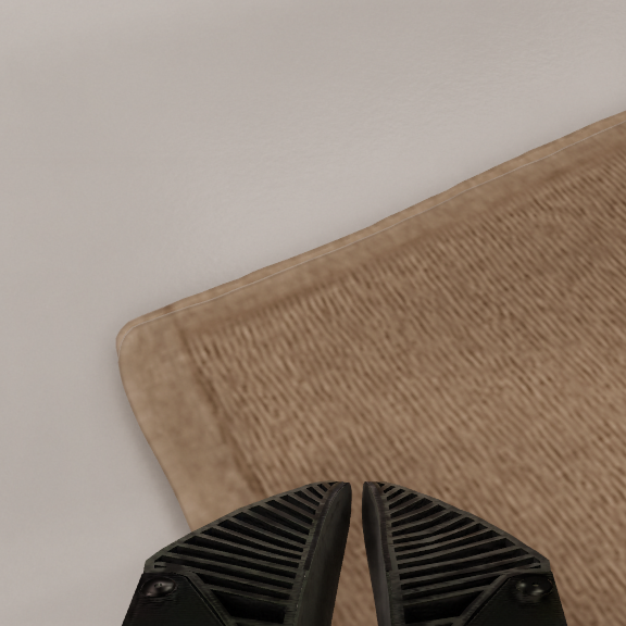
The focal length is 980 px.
forward end effector travel left to the point at <40, 490>: 3 cm
end effector advance needed to reach the point at <41, 195>: 11 cm
the point at <52, 329> L/R of the jaws: left
side offset from the jaws to the point at <41, 195>: 10 cm left
